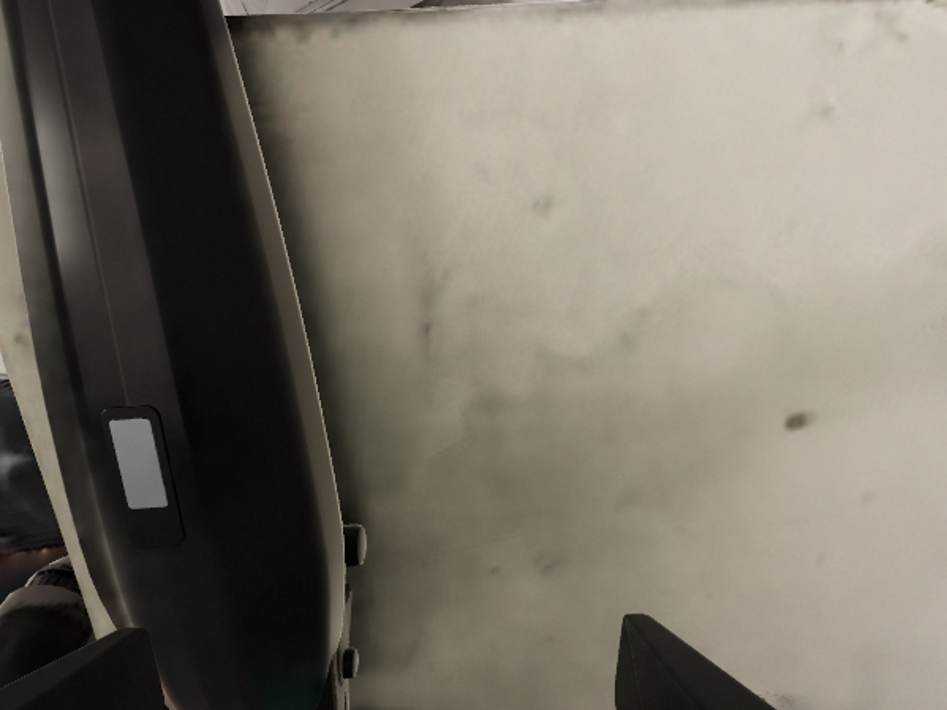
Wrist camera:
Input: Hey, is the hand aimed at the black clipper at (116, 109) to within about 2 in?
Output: No
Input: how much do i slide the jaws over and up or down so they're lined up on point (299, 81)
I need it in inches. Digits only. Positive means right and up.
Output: (-0.9, +2.9)
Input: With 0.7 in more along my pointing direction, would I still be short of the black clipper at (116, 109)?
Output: Yes
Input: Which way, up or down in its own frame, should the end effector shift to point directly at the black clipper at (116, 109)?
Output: up
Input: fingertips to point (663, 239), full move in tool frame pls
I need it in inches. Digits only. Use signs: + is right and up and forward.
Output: (+2.1, +1.7, +3.0)
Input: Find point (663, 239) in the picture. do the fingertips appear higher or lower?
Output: Lower
